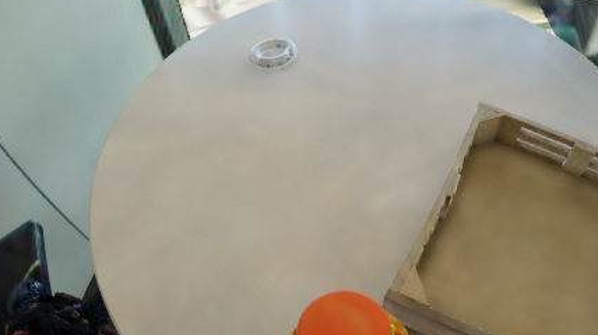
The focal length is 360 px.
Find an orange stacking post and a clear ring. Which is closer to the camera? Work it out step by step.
Orange stacking post: at (337, 321), depth ≈ 13.5 cm
Clear ring: at (260, 48), depth ≈ 60.2 cm
Depths: 13.5 < 60.2
Closer: orange stacking post
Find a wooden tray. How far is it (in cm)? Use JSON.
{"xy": [510, 239], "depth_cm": 35.5}
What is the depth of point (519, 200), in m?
0.389
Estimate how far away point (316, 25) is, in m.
0.684
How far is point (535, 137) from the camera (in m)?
0.416
